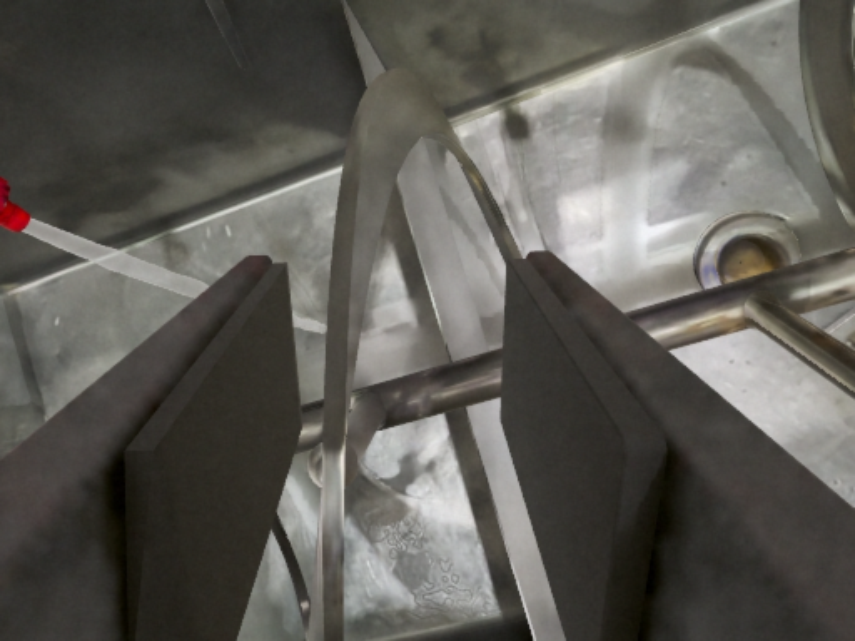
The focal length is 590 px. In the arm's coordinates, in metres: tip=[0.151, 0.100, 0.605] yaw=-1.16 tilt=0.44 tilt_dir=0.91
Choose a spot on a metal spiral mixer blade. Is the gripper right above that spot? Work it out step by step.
Metal spiral mixer blade: at (331, 438)
Going straight down, the gripper lands at: (521, 333)
Error right in the image ≈ -0.055 m
Error up in the image ≈ -0.037 m
Image right, in the arm's axes = (cos(yaw), sin(yaw)) = (cos(-1.16), sin(-1.16)) = (0.399, -0.917)
Image up, in the arm's axes = (-sin(yaw), cos(yaw)) = (0.917, 0.399)
Move = error right · image right + error up · image up = -0.055 · (0.399, -0.917) + (-0.037) · (0.917, 0.399) = (-0.056, 0.036) m
New position = tip + move = (0.151, 0.100) + (-0.056, 0.036) = (0.095, 0.136) m
Length of the move = √((-0.056)² + 0.036²) = 0.067 m
Lined up (within 0.02 m)? 0.067 ≥ 0.02, so no
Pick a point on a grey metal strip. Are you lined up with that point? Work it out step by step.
Grey metal strip: at (455, 338)
Going straight down, the gripper lands at: (521, 333)
Error right in the image ≈ -0.045 m
Error up in the image ≈ -0.002 m
Image right, in the arm's axes = (cos(yaw), sin(yaw)) = (cos(-1.16), sin(-1.16)) = (0.399, -0.917)
Image up, in the arm's axes = (-sin(yaw), cos(yaw)) = (0.917, 0.399)
Move = error right · image right + error up · image up = -0.045 · (0.399, -0.917) + (-0.002) · (0.917, 0.399) = (-0.020, 0.040) m
New position = tip + move = (0.151, 0.100) + (-0.020, 0.040) = (0.131, 0.140) m
Length of the move = √((-0.020)² + 0.040²) = 0.045 m
Lined up (within 0.02 m)? 0.045 ≥ 0.02, so no
